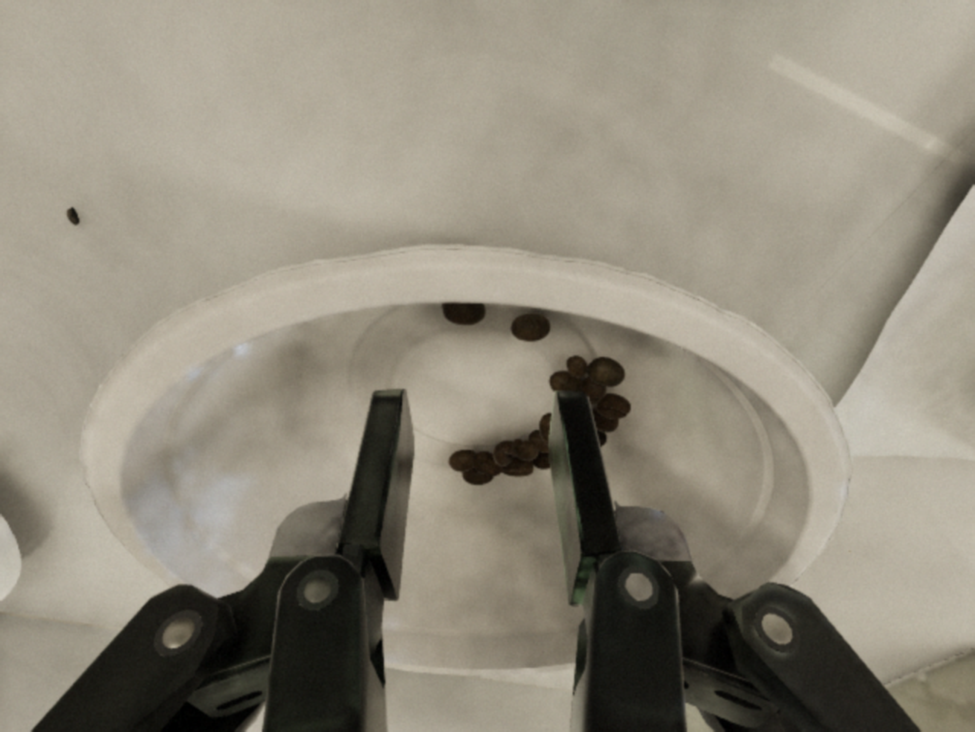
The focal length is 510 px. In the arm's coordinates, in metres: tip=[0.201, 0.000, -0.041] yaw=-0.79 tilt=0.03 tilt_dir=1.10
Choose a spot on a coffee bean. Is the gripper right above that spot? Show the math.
Coffee bean: at (532, 322)
Going straight down, the gripper lands at: (483, 333)
Gap right in the image ≈ 0.013 m
Gap up in the image ≈ 0.007 m
Image right, in the arm's axes = (cos(yaw), sin(yaw)) = (cos(-0.79), sin(-0.79)) = (0.704, -0.710)
Image up, in the arm's axes = (-sin(yaw), cos(yaw)) = (0.710, 0.704)
Move = gap right · image right + gap up · image up = 0.013 · (0.704, -0.710) + 0.007 · (0.710, 0.704) = (0.014, -0.004) m
Target = tip + move = (0.201, 0.000) + (0.014, -0.004) = (0.215, -0.004) m
Distance to move = √(0.014² + (-0.004)²) = 0.015 m
Lined up (within 0.02 m)? 0.015 < 0.02, so yes
